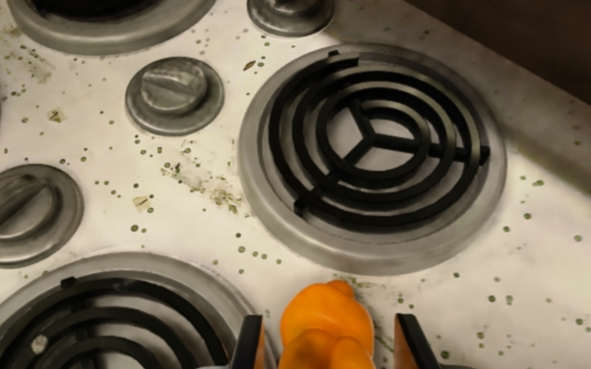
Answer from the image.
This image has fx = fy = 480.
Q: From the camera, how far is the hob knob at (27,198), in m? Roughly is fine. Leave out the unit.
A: 0.22
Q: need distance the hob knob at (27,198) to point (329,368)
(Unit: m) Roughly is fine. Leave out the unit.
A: 0.16
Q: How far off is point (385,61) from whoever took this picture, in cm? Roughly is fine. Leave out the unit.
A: 27
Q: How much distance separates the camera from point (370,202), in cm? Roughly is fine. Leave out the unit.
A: 22
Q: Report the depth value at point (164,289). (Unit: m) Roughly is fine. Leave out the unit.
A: 0.20
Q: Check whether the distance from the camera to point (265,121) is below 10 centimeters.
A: no
